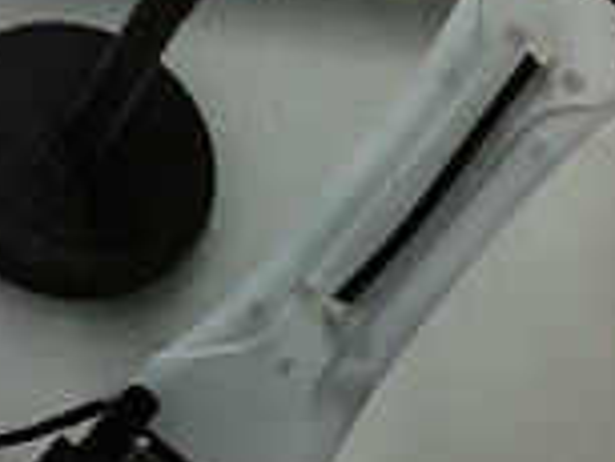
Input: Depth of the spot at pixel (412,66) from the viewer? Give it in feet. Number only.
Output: 4.2
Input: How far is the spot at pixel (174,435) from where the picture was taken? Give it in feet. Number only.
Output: 3.0
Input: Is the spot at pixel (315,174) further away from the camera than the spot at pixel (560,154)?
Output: yes
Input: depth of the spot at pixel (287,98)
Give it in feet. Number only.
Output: 4.1
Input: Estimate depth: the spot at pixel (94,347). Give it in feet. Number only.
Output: 3.9
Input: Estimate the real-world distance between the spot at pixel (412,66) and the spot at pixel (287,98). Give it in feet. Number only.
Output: 0.2
